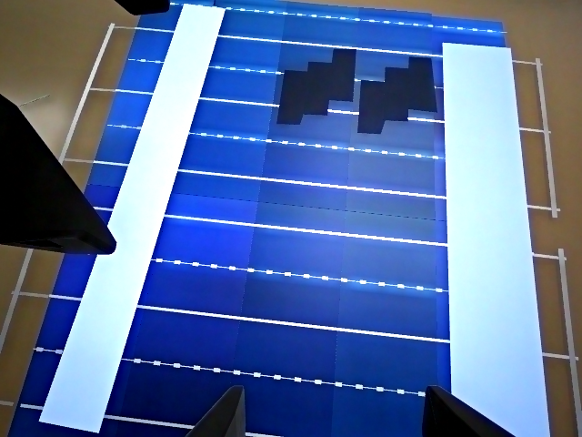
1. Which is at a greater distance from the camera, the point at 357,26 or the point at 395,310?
The point at 357,26
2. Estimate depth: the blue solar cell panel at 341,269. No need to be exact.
17cm
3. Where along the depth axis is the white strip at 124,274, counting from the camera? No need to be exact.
17cm
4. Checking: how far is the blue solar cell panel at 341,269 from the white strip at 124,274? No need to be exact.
8cm
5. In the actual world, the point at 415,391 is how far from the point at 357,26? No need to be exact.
16cm
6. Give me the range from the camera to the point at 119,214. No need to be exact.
18cm
